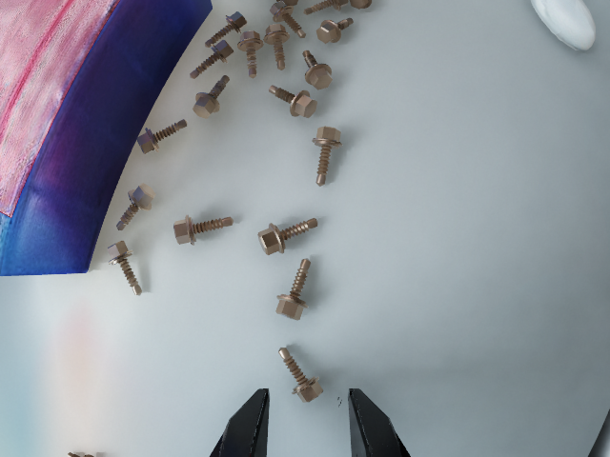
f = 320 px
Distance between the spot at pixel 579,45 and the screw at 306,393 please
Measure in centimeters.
23.9 centimeters
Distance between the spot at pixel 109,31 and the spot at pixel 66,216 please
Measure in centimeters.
6.2 centimeters
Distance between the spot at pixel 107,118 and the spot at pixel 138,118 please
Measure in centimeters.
2.0 centimeters
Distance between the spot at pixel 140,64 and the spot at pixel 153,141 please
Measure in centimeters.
3.1 centimeters
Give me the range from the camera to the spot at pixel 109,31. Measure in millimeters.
73 millimeters
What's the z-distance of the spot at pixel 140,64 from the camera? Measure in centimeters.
9.6 centimeters
